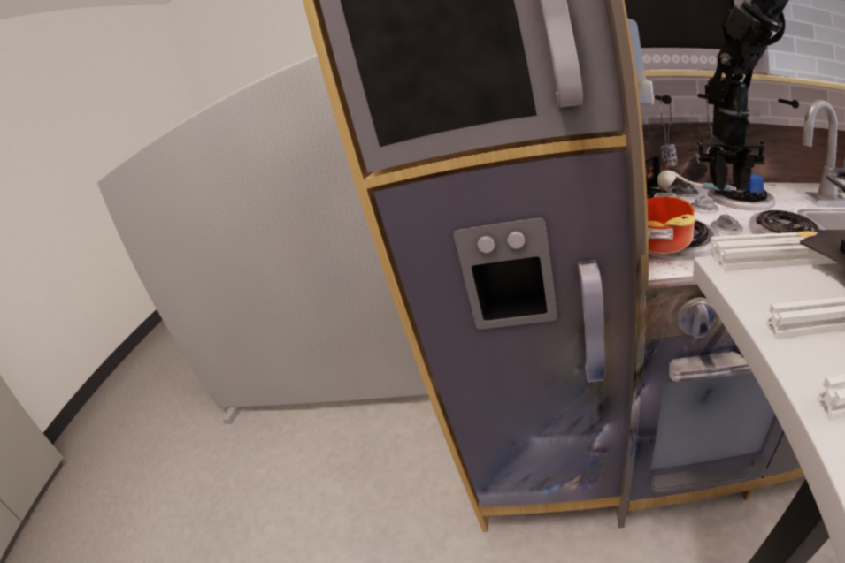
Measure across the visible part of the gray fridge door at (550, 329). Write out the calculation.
Physical span ~ 28.5 cm
Edges: (422, 344), (631, 321)
Span in the image = sqrt((631 - 422)**2 + (344 - 321)**2) = 210 px
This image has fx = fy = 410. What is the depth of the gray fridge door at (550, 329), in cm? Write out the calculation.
Depth = focal length * physical span / span in the image = 410 * 28.5 / 210 = 55.6 cm
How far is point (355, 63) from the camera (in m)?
0.356
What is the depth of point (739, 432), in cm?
63.3
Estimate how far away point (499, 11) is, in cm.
31.7
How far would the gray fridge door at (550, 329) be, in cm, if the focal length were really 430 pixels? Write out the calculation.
Depth = focal length * physical span / span in the image = 430 * 28.5 / 210 = 58.4 cm
